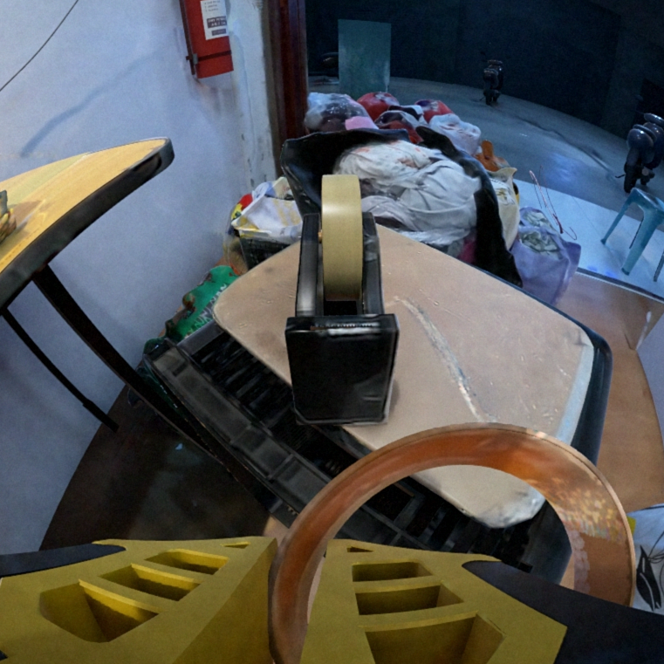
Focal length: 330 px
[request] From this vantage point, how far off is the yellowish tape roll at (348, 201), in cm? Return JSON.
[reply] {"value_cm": 18.5}
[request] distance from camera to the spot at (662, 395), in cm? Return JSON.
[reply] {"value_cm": 72.7}
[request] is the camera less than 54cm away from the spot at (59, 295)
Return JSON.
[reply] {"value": true}
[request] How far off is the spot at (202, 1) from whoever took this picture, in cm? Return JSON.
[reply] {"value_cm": 55.2}
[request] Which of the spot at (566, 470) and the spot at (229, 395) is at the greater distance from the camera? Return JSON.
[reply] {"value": "spot at (229, 395)"}
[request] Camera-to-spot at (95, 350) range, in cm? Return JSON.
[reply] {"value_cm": 28.4}
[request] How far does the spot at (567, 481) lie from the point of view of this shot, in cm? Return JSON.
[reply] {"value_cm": 6.0}
